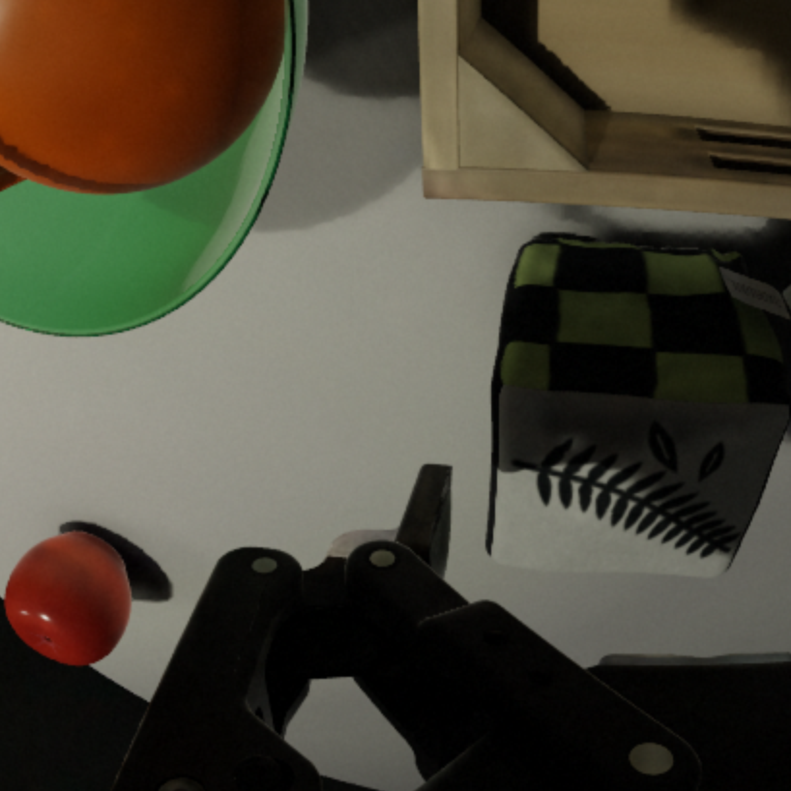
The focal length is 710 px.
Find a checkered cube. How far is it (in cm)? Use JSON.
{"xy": [590, 397], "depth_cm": 16.7}
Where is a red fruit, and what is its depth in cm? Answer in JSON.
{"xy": [68, 619], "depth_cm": 31.3}
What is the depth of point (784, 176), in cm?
16.3
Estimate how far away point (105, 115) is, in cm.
9.3
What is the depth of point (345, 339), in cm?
26.4
